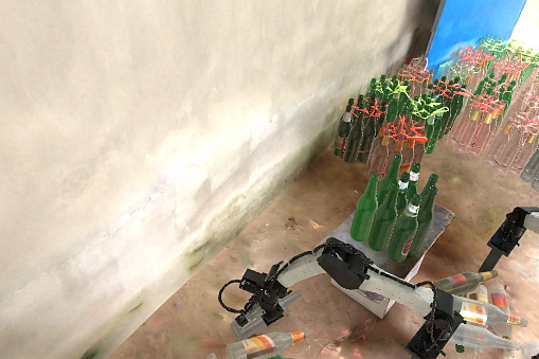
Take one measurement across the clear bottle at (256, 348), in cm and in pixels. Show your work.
True size ≈ 27.5 cm
Opposite edges: (227, 357), (311, 332)
Apparent size = √((311 − 227)² + (357 − 332)²) = 88 px
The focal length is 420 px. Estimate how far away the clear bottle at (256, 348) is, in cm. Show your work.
Distance = focal length × true size / apparent size = 420 × 27.5 / 88 = 131.2 cm
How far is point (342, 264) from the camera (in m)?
1.076
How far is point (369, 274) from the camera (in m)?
1.089
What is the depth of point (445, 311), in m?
1.078
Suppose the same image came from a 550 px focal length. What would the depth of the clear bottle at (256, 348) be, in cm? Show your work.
Distance = focal length × true size / apparent size = 550 × 27.5 / 88 = 171.9 cm
